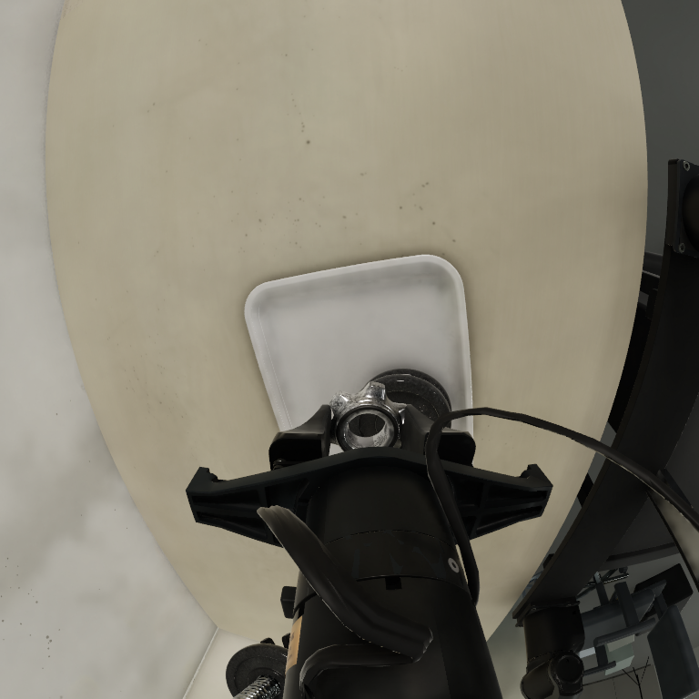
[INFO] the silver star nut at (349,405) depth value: 0.200m
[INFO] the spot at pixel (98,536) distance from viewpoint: 0.416m
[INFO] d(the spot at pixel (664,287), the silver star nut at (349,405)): 0.290m
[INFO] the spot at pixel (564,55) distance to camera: 0.180m
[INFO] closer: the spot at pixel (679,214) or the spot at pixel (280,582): The spot at pixel (679,214)
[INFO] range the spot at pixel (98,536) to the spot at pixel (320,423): 0.549m
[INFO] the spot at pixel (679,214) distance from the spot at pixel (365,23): 0.307m
